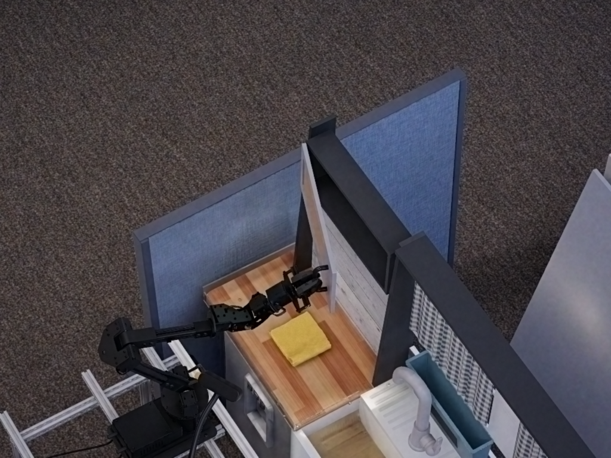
Query: Can you tell how far the microwave door at (x=313, y=206) is from the camera? [meters] Tell me briefly.
Result: The range from the camera to the microwave door at (x=313, y=206) is 4.11m.
Query: Is the point at (x=204, y=352) located more distant from the camera compared to the point at (x=446, y=311)? Write 1 for yes and 0 for no.
Result: 1
Query: I'd like the distance from the camera to the tap spout at (x=422, y=388). [meters] Tell me briefly.
Result: In camera coordinates, the tap spout at (x=422, y=388) has a depth of 4.12m.
Query: How far away from the viewer does the folded yellow cloth at (x=301, y=342) sit? [meters] Tell me briefly.
Result: Measured from the camera, the folded yellow cloth at (x=301, y=342) is 4.42m away.
